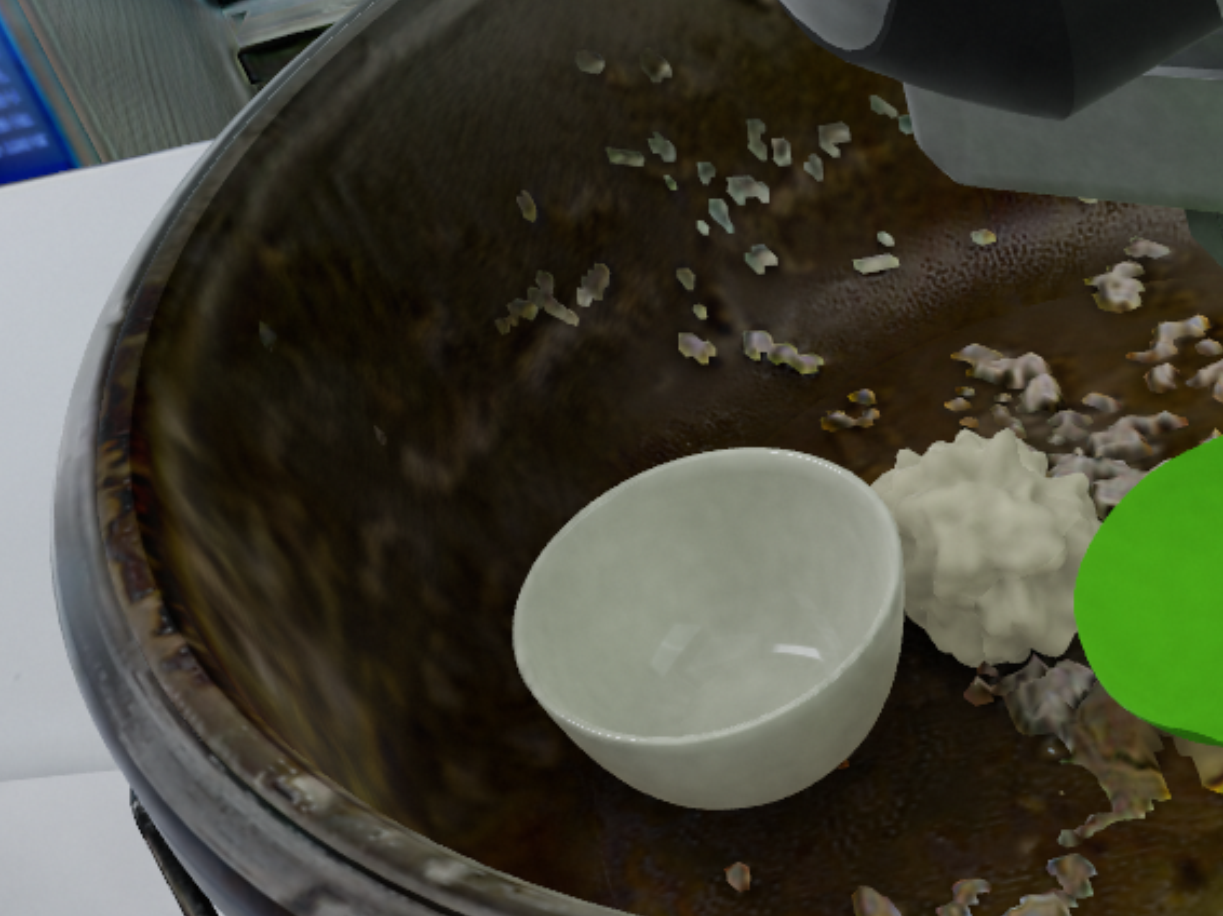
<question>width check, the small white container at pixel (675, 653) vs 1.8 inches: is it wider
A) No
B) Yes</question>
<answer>B</answer>
